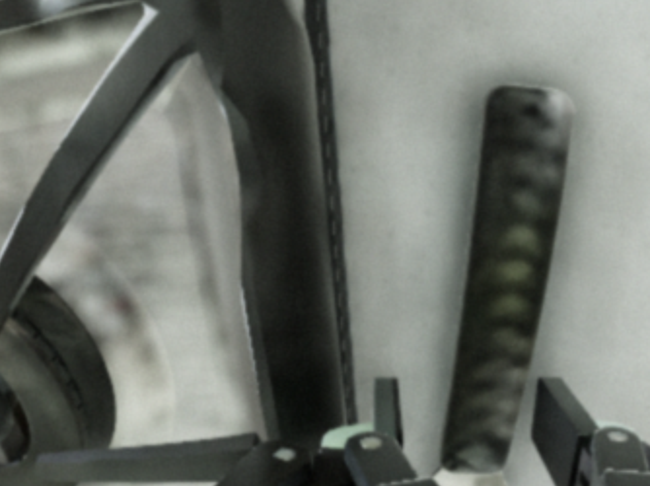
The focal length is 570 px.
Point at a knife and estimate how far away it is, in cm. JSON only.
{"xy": [503, 212], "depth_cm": 14.3}
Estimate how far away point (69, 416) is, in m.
0.185
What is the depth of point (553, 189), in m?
0.140
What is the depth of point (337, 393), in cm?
16.0
